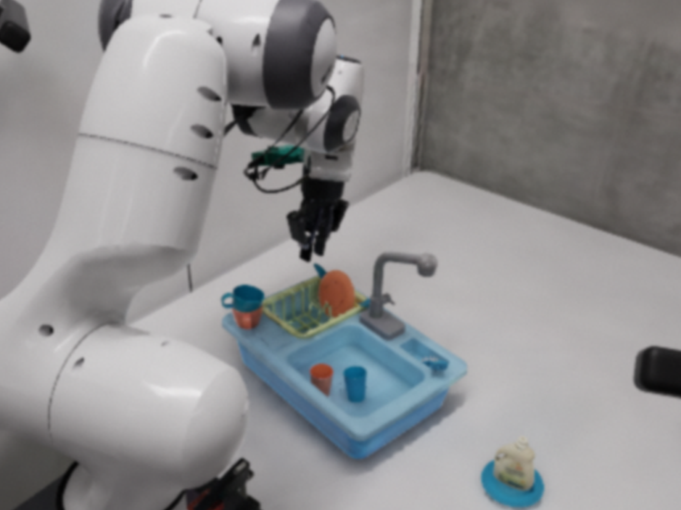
[request] Distance of the blue saucer @ (x=533, y=491) from the lens? Round it.
[reply] That's 1.1 m.
[request] Which would the camera see as farther away: the light blue toy sink @ (x=277, y=348) or point (x=652, y=29)?
[reply] Point (x=652, y=29) is the farther one.
[request] Using depth, how far is the light blue toy sink @ (x=277, y=348) from the orange plate @ (x=334, y=290)? Round it.
[reply] That's roughly 0.2 m.
[request] Please report the distance between the lens and point (x=593, y=472). Round it.
[reply] Close to 1.1 m.
[request] Am I right that point (x=678, y=451) is closer to the camera than the orange plate @ (x=334, y=290), or not?
[reply] yes
[request] What's the as-the-crow-flies distance from the blue saucer @ (x=533, y=491) to the grey toy faucet @ (x=388, y=332)? Round it.
[reply] About 0.4 m.
